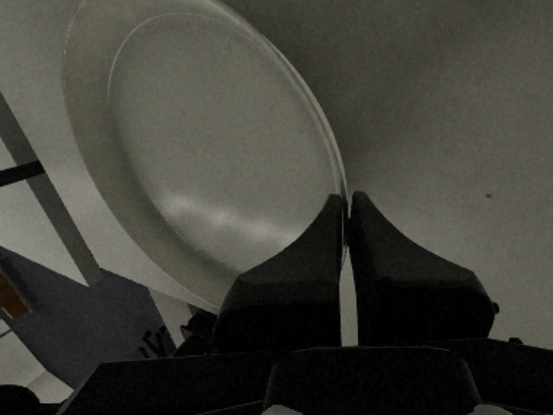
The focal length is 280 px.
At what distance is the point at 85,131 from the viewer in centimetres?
20.5

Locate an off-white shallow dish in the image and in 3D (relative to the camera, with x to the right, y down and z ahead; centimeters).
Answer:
(195, 118), at (-3.8, -4.9, 16.2)

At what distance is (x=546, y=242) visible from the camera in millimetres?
125

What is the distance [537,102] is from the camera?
0.100 meters

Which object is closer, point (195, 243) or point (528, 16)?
point (528, 16)

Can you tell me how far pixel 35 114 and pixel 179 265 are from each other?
0.287 metres

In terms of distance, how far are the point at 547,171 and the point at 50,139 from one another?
483mm

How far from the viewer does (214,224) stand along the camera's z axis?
0.200 metres

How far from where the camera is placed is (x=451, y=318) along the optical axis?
48mm

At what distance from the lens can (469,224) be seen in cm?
14.6

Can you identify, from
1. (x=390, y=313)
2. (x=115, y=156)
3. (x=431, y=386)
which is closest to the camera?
(x=431, y=386)

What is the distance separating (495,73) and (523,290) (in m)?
0.132

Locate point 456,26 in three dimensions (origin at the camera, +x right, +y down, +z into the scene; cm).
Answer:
(8.3, -8.3, 10.6)

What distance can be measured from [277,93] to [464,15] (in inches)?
3.62

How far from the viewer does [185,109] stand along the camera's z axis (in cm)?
16.3

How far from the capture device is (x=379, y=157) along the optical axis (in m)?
0.160

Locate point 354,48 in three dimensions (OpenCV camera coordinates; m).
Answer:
(0.044, -0.086, 0.138)

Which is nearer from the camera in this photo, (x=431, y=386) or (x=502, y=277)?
(x=431, y=386)
